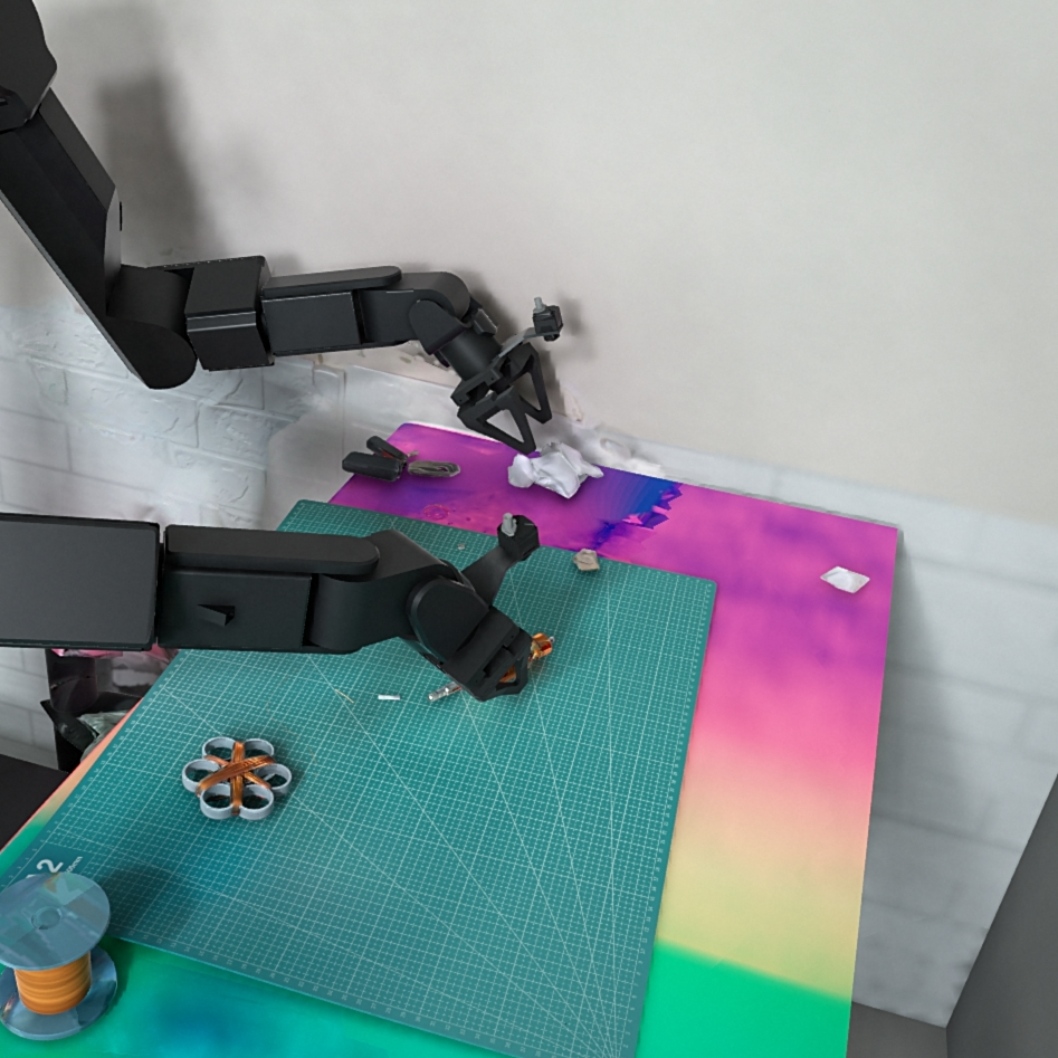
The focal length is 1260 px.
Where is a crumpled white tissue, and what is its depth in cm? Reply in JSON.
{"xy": [550, 469], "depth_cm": 140.0}
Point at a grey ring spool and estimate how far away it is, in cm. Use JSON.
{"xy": [246, 780], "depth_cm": 96.9}
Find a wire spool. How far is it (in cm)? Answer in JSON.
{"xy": [47, 951], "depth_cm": 74.6}
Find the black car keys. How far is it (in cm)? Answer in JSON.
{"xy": [384, 466], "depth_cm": 140.2}
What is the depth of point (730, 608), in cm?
124.5
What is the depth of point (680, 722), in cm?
108.2
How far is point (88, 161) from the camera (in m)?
1.226
